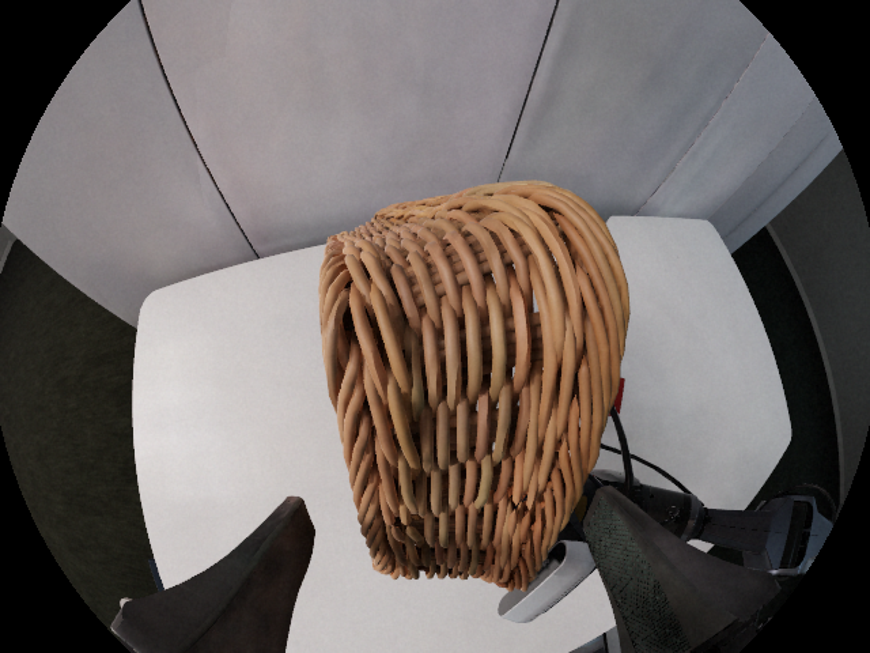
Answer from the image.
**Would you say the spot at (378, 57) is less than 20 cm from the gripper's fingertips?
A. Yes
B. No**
B

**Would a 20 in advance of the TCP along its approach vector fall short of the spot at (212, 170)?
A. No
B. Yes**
A

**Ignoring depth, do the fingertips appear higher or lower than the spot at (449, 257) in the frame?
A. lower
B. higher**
A

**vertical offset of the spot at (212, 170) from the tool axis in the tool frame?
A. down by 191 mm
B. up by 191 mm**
B

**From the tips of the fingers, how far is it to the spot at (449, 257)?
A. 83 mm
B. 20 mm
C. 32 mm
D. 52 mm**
A

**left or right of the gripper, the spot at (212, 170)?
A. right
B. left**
B

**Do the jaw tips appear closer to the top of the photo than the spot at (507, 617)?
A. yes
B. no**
A

